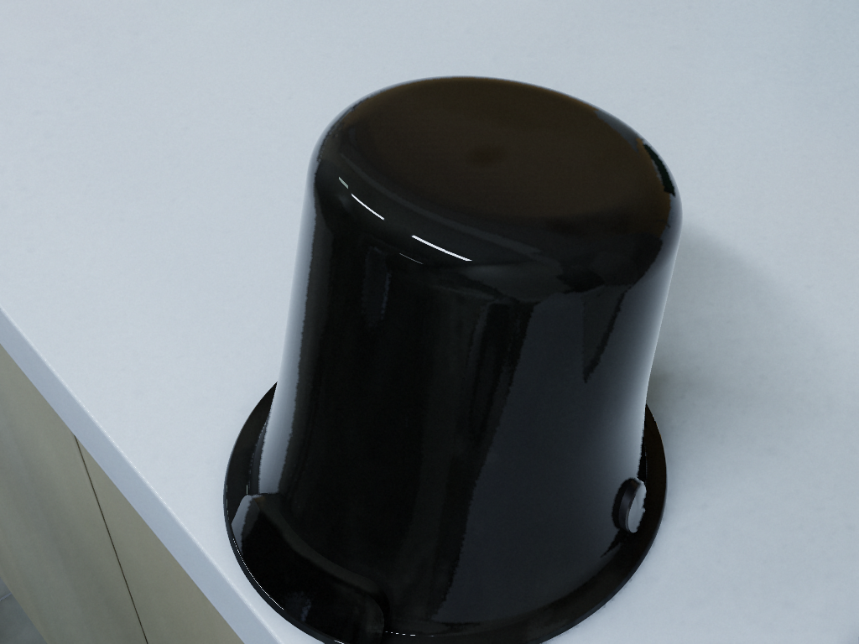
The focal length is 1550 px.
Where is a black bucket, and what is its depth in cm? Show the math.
Pixel: (465, 506)
Edge pixels: (282, 352), (650, 373)
Size in pixels = √((650 - 282)² + (373 - 352)²) = 369 px
Real size ≈ 13.0 cm
Depth = focal length × real size / size in pixels = 1550 × 13.0 / 369 = 54.6 cm
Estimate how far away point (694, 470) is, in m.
0.61
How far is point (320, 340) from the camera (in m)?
0.53
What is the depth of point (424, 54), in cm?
80.6
